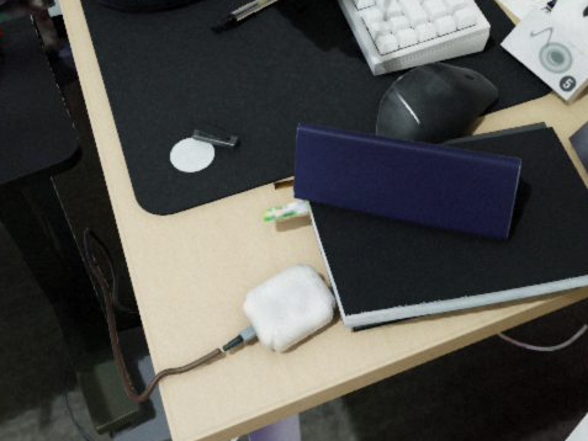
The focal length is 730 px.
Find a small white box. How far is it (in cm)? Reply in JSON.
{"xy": [552, 40], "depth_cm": 67.4}
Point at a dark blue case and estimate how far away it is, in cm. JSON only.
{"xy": [406, 173], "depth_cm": 53.5}
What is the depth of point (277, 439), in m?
0.615
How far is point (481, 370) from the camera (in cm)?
128.8
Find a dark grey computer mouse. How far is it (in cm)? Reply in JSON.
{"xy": [460, 93], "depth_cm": 62.5}
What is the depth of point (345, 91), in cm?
67.8
